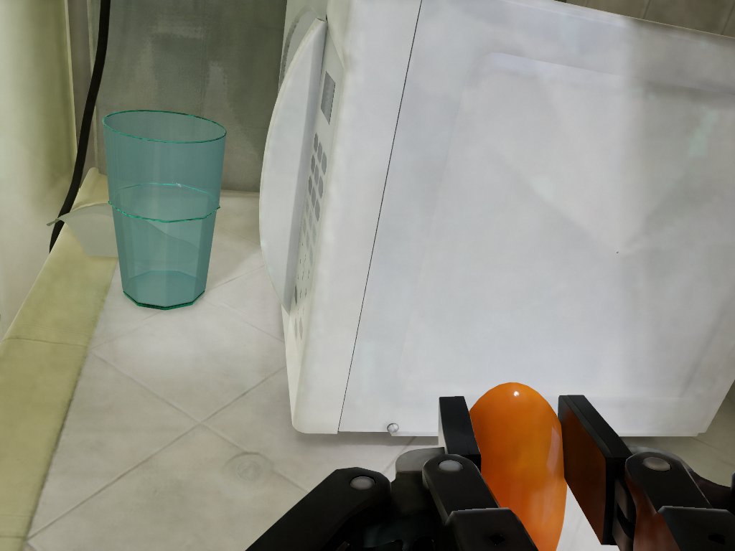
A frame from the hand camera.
- Find how much deeper the black cord at column 86, row 123 is than pixel column 567, row 323 in this image. Give it in millimeters. Answer in JSON.
- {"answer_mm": 218}
- Depth estimate for the teal plastic cup at column 158, row 265, please. Give it in millimeters. Answer in JSON.
- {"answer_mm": 439}
- Which lies at the greater depth: pixel column 620, row 517 or pixel column 269, row 453? Answer in JSON.
- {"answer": "pixel column 269, row 453"}
- How far off is the teal plastic cup at column 158, row 265 from the black cord at column 86, row 123 (millimeters)? Answer in JSON.
- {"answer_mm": 205}
